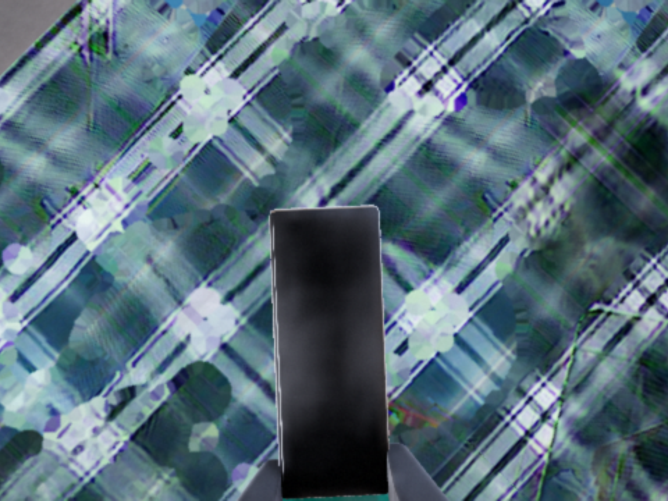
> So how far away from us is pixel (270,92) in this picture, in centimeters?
Approximately 16.3 cm
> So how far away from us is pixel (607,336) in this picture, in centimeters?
Approximately 16.1 cm
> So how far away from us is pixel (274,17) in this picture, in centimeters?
Approximately 16.4 cm
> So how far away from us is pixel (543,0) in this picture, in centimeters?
Approximately 16.5 cm
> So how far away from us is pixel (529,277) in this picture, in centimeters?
Approximately 16.2 cm
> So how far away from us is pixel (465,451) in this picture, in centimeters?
Approximately 16.0 cm
